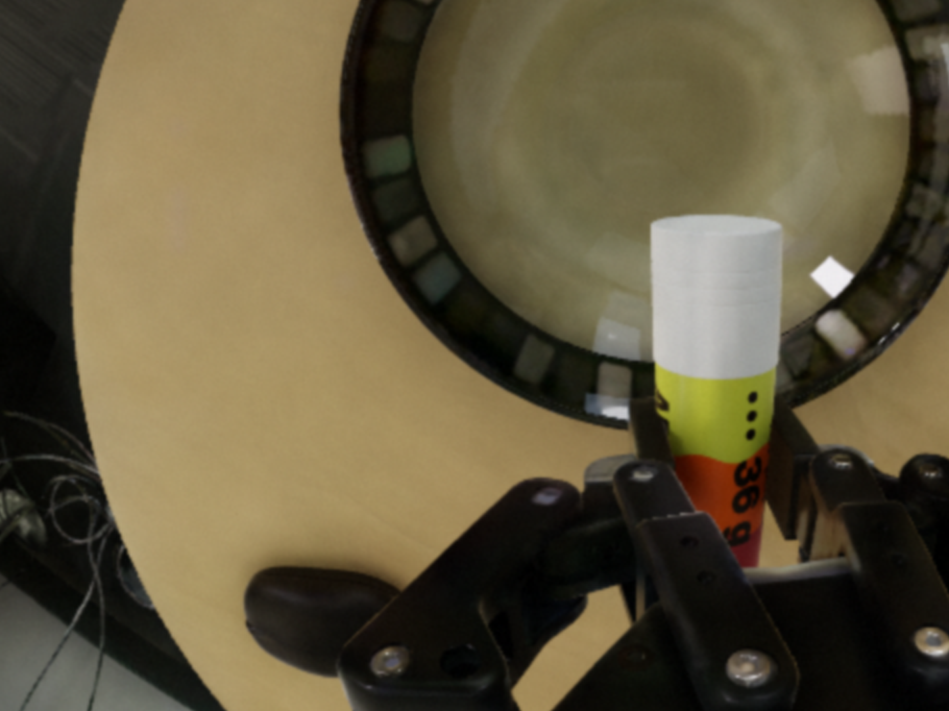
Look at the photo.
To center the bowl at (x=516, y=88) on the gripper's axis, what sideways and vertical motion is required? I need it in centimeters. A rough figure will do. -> Left: 5cm, up: 9cm
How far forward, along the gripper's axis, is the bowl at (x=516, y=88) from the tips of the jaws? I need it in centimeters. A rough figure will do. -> 8cm
